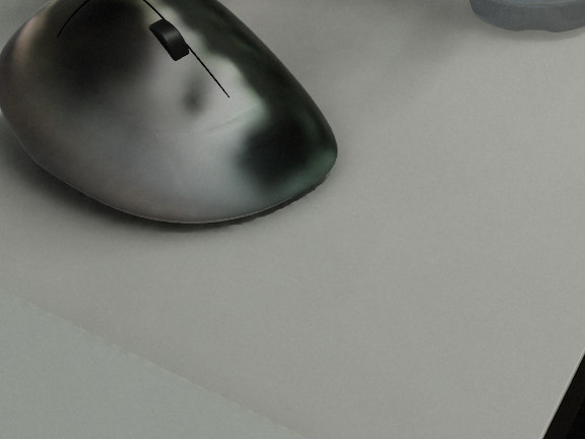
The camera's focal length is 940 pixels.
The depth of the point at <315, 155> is 33 cm.
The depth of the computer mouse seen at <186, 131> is 31 cm.
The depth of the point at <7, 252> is 32 cm.
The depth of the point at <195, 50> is 31 cm.
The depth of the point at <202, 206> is 31 cm.
